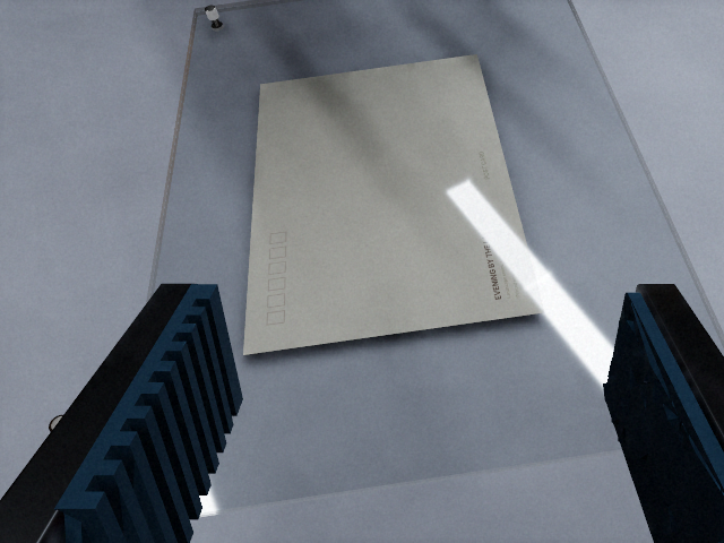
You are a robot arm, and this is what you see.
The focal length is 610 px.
Does the spot at pixel (662,96) lie closer than 210 mm to the tips of the claw? no
State whether the spot at pixel (656,62) appears left or right of the gripper. right
Estimate the camera's range to the spot at pixel (656,62). Report lengths in millimeters. 354 mm
